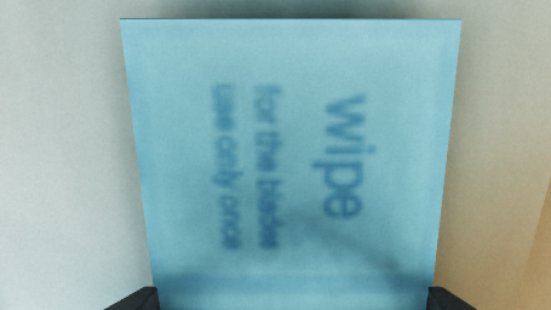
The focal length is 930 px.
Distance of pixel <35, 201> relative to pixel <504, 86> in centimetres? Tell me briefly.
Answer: I'd say 8.7 cm.
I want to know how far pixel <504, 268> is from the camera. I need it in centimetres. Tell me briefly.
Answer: About 17.9 cm from the camera.
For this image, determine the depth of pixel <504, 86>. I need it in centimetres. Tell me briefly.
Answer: Depth: 15.8 cm.
